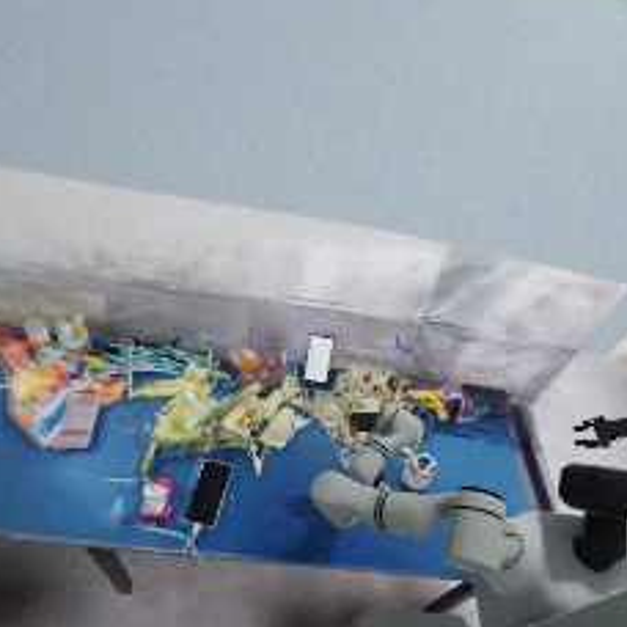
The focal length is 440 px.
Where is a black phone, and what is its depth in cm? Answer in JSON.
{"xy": [213, 490], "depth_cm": 112.1}
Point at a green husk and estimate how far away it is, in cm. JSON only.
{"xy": [188, 413], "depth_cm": 122.5}
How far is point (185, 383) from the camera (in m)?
1.26
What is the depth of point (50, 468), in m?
1.10
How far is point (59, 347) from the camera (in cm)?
128.7
